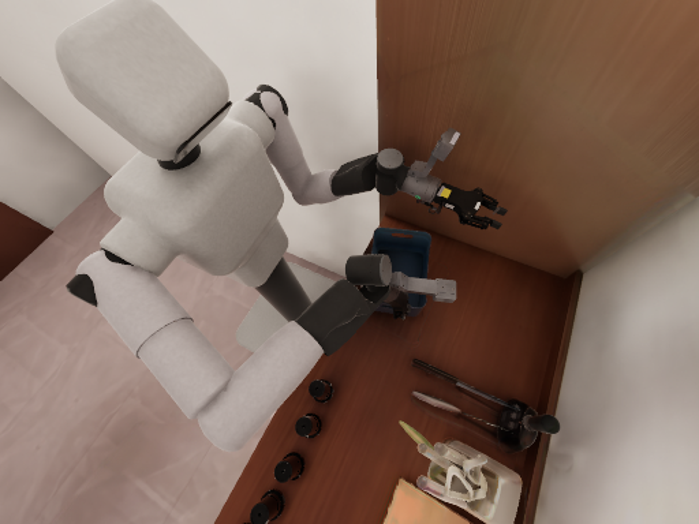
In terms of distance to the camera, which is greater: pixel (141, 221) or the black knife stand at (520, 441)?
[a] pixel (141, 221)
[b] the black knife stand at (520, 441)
b
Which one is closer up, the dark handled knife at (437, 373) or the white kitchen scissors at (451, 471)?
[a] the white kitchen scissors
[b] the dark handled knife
a
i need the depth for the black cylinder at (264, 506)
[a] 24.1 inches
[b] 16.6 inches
a
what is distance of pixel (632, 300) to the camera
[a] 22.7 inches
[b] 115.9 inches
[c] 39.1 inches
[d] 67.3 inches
a
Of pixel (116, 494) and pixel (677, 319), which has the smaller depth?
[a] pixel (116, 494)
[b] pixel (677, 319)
b
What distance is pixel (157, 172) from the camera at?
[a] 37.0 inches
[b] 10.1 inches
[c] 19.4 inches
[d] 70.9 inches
c
